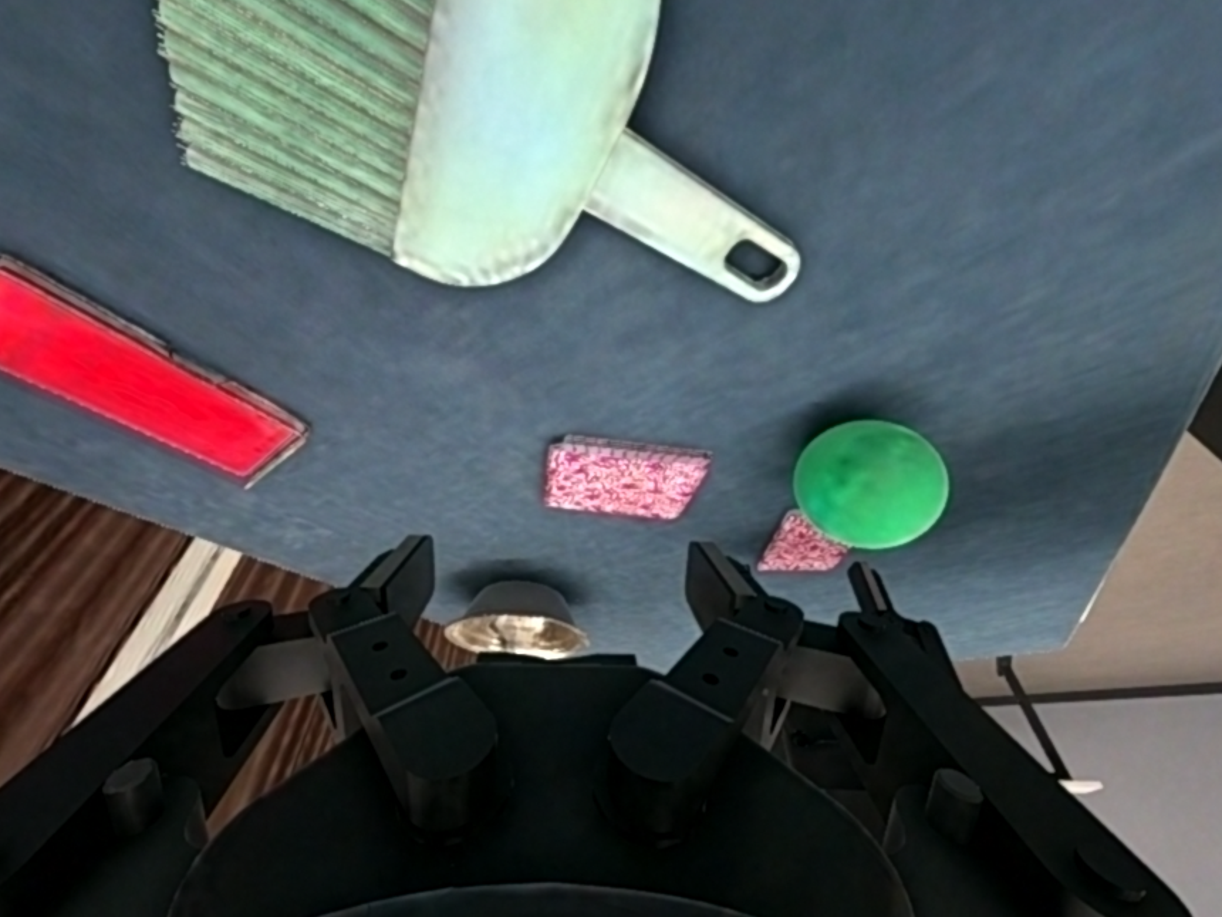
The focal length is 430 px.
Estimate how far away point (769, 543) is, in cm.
33.3
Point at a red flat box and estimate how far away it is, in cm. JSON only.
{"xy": [243, 441], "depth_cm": 24.2}
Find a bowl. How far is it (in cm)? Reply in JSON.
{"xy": [489, 621], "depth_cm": 44.7}
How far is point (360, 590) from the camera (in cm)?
10.2
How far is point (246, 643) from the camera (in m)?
0.084
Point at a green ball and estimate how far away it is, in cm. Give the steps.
Position in the image: (888, 481)
Opposite edges: (871, 421), (871, 548)
Apparent size = 548 - 421 = 127 px
True size ≈ 6.0 cm
Depth = focal length × true size / apparent size = 430 × 6.0 / 127 = 20.3 cm
